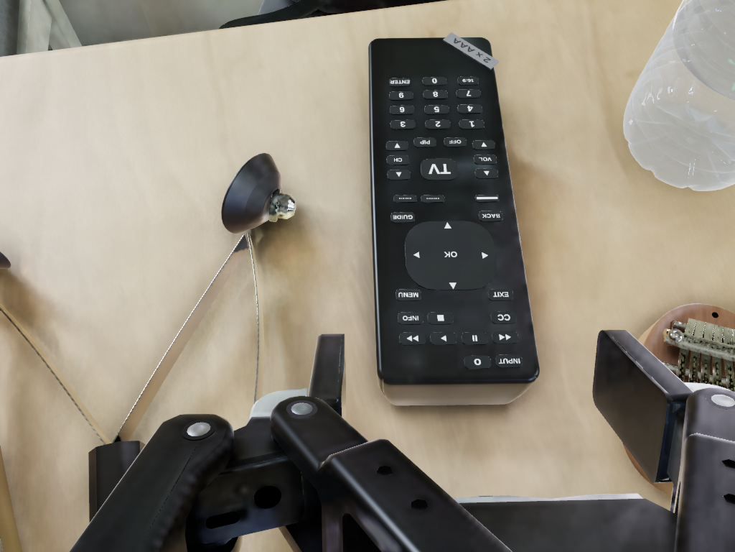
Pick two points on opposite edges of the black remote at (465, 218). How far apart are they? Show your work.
Physical size ≈ 5.5 cm
Opposite edges: (371, 222), (516, 216)
Apparent size = √((516 - 371)² + (222 - 216)²) = 145 px
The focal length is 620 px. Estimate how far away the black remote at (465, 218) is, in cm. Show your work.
Distance = focal length · physical size / apparent size = 620 · 5.5 / 145 = 23.5 cm
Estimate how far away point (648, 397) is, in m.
0.14
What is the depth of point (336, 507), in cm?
9.5
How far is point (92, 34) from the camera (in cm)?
113.8
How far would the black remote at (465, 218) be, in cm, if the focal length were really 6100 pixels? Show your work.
Distance = focal length · physical size / apparent size = 6100 · 5.5 / 145 = 231.4 cm
